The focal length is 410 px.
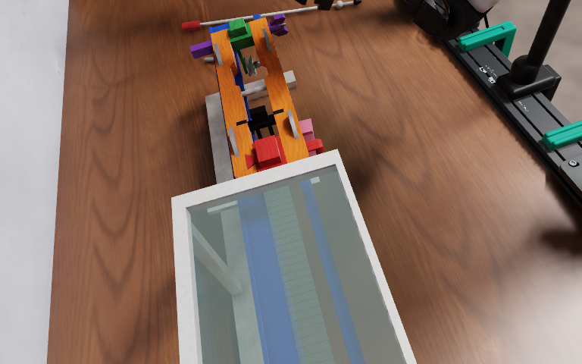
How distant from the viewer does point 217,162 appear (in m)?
0.68

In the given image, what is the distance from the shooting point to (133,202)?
686 millimetres

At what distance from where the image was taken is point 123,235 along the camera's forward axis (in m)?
0.65

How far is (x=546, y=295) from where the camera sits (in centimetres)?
48.8

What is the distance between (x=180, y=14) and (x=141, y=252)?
0.61 meters

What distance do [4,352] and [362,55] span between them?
0.71m

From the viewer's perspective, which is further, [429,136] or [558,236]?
[429,136]

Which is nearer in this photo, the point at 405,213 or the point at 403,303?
the point at 403,303

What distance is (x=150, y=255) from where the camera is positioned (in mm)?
623

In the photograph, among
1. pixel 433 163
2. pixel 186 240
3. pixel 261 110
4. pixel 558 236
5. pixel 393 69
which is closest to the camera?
pixel 186 240

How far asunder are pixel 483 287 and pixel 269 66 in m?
0.39

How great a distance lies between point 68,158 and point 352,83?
0.54 m

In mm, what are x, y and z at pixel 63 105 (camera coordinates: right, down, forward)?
(-476, -161, 868)

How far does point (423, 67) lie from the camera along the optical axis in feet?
2.40

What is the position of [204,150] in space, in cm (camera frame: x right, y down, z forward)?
(-15.1, -5.5, 72.0)

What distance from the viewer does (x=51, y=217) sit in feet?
2.26

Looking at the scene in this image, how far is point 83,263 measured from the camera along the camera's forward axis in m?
0.64
